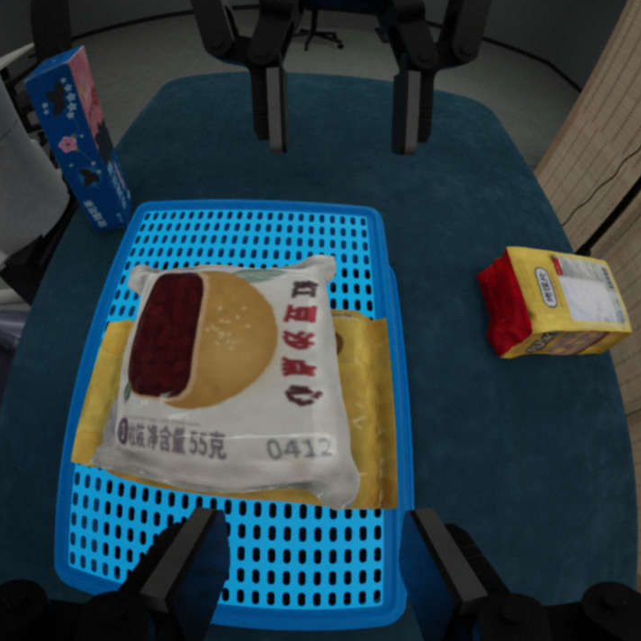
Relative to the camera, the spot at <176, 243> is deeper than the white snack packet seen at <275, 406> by 11.8 centimeters.
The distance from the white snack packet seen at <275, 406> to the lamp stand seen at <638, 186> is 85.6 centimeters.
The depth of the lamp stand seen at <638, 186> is 47.6 centimeters.
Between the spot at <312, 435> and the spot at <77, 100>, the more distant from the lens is the spot at <77, 100>.
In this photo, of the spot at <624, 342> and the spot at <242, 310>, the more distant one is the spot at <624, 342>.
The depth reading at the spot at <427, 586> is 5.5 centimeters.
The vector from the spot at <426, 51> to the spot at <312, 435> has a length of 14.8 centimeters.
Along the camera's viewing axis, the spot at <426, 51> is 10.2 centimeters out.
